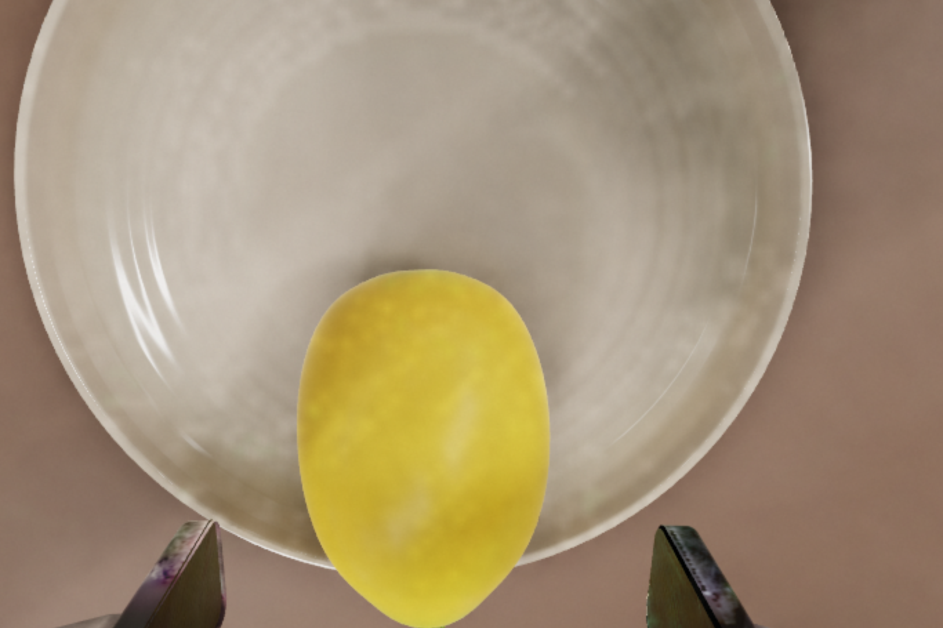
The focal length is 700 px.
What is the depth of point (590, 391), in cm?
20.9
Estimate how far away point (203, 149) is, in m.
0.193
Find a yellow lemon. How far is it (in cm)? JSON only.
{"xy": [435, 392], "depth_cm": 14.7}
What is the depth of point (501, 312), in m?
0.162
